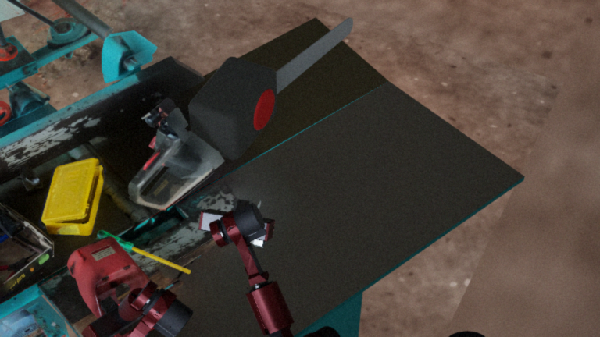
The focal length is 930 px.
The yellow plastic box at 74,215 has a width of 0.12 m.
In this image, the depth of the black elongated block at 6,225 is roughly 2.21 m.
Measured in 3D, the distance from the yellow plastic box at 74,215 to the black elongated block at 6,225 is 0.16 m.
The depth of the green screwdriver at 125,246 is 2.20 m.
